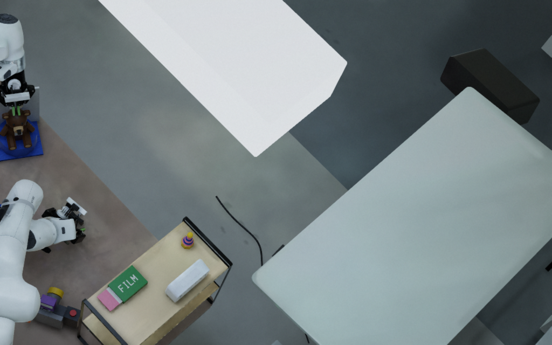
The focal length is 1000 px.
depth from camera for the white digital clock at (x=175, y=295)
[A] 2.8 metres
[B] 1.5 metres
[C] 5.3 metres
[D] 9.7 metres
[A] 2.8 metres
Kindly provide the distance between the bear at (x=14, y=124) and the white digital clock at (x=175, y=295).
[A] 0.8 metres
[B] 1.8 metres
[A] 0.8 metres
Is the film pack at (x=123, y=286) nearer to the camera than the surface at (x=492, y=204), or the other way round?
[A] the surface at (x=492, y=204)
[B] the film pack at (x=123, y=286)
[B] the film pack at (x=123, y=286)
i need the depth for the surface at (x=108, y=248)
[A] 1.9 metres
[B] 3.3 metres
[B] 3.3 metres
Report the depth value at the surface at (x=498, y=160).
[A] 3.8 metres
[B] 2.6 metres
[A] 3.8 metres
